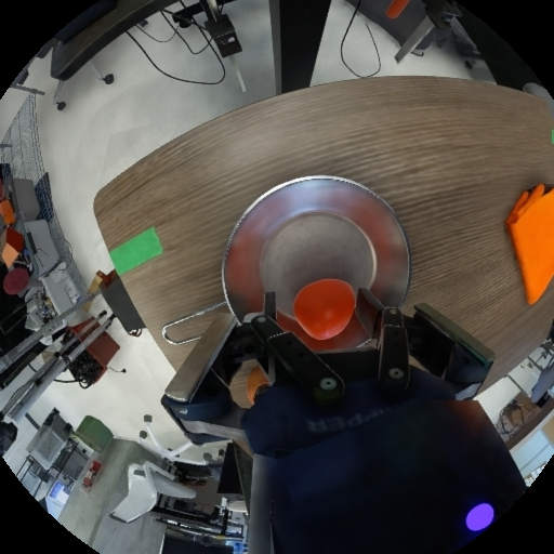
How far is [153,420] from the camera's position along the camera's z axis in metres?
1.337

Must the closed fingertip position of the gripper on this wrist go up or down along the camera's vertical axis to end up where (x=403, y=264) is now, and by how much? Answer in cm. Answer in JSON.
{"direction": "up", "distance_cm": 2.6}

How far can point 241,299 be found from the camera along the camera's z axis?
163mm

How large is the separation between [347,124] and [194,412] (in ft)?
0.627

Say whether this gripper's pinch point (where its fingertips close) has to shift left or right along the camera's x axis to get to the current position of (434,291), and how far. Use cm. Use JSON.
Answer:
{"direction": "right", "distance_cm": 11.9}

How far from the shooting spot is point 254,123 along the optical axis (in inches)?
5.39

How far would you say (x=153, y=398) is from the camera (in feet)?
4.048

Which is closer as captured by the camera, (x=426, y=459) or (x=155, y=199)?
(x=426, y=459)

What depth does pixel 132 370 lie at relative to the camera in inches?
45.33

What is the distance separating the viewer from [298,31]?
21.2 centimetres

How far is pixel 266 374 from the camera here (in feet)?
0.358

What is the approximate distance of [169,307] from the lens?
18.7 cm

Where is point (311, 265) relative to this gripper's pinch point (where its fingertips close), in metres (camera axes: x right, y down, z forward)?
(-0.004, -0.026, 0.001)

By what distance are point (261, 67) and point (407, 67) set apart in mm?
641

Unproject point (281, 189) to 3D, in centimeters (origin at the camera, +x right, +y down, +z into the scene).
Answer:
(0.3, -5.3, 13.1)

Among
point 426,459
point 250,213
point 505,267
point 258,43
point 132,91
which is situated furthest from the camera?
point 132,91

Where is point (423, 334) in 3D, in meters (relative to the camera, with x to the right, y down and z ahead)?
(0.086, 0.034, 0.110)

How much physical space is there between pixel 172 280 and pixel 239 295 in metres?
0.065

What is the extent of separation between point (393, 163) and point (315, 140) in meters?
0.063

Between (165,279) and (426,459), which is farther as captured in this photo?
(165,279)

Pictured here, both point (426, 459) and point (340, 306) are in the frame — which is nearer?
point (426, 459)

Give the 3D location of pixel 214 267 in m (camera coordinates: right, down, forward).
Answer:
(-0.049, -0.007, 0.174)

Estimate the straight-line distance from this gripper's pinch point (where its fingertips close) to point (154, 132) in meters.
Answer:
0.998

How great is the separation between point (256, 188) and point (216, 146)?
1.77 inches

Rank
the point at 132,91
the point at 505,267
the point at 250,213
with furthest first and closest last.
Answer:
the point at 132,91
the point at 505,267
the point at 250,213

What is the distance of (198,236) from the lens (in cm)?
16.5

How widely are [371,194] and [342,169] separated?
3.3cm
